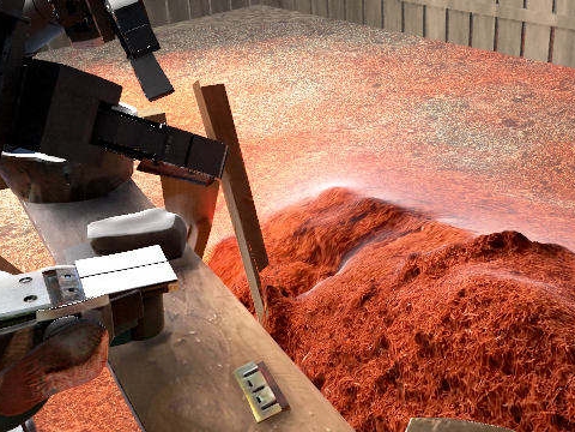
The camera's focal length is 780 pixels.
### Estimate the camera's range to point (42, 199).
1.16m.

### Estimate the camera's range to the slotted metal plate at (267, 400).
0.73m.

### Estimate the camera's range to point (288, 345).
1.77m.

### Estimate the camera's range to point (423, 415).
1.30m.

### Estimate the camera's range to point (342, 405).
1.48m.

